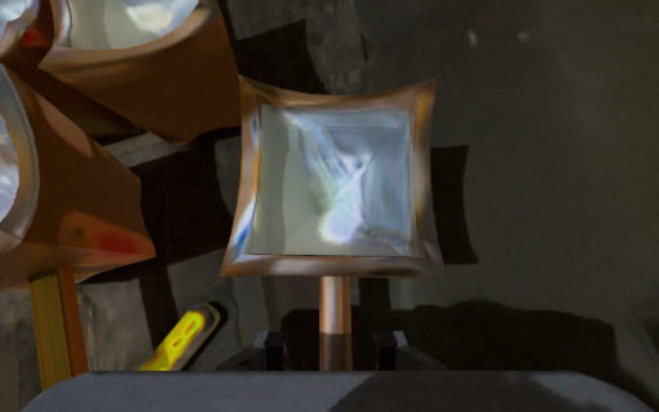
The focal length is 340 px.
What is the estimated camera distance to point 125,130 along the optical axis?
28.7 centimetres

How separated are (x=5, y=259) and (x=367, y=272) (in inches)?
6.47

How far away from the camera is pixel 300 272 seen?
15.3 cm

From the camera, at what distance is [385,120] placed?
0.582ft

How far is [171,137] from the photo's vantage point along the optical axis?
272mm

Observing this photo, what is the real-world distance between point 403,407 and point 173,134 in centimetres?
25.0

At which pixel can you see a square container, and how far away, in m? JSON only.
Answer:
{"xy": [363, 183], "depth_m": 0.189}

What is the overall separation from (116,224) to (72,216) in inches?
1.73

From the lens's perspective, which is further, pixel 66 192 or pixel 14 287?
pixel 14 287

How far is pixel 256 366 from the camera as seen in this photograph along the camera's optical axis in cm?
15.3

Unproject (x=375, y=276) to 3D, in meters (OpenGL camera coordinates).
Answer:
(0.020, -0.031, -0.149)

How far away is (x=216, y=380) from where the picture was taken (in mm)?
119

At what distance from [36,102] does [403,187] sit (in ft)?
0.648

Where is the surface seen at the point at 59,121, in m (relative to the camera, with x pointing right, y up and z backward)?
(-0.155, 0.048, -0.194)

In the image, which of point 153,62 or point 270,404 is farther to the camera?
point 153,62

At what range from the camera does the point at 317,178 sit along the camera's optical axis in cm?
19.3

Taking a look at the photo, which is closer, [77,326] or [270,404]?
[270,404]

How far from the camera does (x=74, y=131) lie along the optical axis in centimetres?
20.5
